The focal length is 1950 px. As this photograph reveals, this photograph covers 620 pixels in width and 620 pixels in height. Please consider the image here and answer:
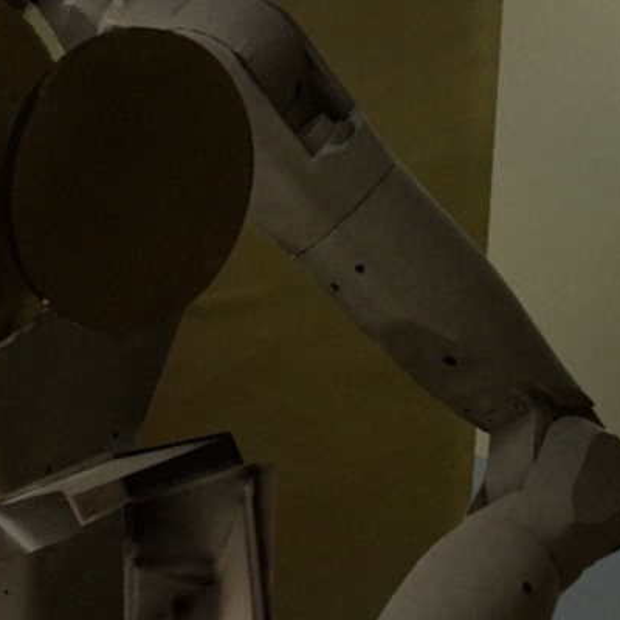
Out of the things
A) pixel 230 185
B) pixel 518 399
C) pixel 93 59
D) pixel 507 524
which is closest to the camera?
pixel 93 59

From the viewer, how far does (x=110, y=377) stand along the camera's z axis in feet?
5.492

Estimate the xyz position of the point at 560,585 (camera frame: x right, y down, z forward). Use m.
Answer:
(0.187, 0.205, 1.448)

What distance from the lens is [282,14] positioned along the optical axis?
1493 millimetres

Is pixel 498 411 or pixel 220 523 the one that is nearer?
pixel 220 523

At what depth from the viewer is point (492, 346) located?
1507mm

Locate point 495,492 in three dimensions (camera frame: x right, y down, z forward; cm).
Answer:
(14.5, 14.2, 152.1)

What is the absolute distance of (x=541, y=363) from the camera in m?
1.530

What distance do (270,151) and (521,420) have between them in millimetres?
295

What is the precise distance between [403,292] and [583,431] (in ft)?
0.588

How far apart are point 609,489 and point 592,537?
0.047 meters

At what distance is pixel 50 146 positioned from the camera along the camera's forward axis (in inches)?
33.51

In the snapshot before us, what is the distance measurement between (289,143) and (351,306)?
0.465 feet

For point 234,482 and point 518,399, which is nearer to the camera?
point 234,482

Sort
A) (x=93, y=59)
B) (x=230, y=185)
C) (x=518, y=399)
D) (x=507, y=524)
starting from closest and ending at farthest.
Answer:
(x=93, y=59), (x=230, y=185), (x=507, y=524), (x=518, y=399)

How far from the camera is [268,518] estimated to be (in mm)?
1000

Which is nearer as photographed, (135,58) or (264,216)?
(135,58)

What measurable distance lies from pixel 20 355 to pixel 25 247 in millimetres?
702

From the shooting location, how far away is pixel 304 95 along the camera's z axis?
1552 millimetres

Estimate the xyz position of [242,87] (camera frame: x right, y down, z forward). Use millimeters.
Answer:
(-50, -164, 1441)

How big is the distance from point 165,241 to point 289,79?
594mm

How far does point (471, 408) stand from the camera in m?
1.557

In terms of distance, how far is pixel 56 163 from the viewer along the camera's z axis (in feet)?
2.807
